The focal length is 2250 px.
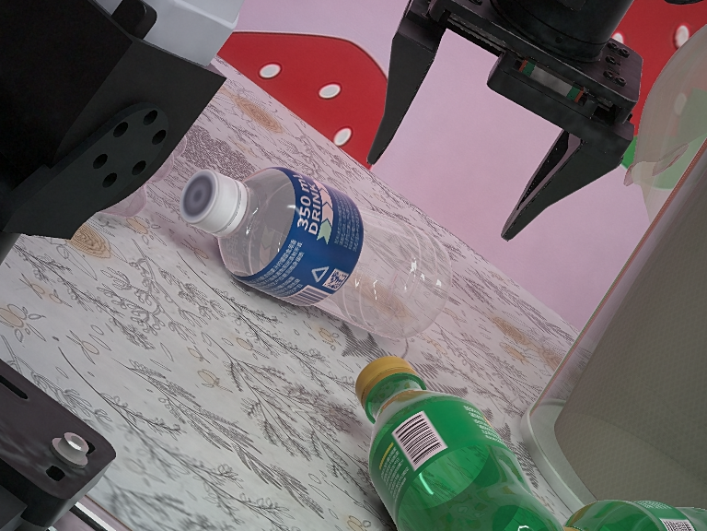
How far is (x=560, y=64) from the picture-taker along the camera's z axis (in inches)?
39.67

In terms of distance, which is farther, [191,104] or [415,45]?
[415,45]

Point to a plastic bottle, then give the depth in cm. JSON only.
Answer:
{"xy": [359, 263], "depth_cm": 117.5}

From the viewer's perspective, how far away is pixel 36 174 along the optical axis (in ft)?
2.472

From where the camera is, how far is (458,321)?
1.359 metres

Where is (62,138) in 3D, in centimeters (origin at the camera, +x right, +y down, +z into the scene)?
(-9.7, -4.2, 74.8)

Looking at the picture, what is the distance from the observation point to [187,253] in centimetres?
115.5

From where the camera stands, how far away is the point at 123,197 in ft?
2.620

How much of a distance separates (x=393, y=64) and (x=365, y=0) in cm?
54.3

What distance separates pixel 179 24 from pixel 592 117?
310mm

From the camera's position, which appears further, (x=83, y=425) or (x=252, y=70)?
(x=252, y=70)

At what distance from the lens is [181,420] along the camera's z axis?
3.176ft

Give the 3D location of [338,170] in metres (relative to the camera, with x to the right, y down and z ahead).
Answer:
(-0.010, -0.063, 1.481)

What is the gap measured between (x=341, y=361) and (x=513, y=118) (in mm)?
435

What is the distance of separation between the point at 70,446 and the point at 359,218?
0.407 m

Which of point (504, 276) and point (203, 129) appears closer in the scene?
point (203, 129)

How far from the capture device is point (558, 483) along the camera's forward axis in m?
1.197

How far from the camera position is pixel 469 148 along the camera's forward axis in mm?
1563
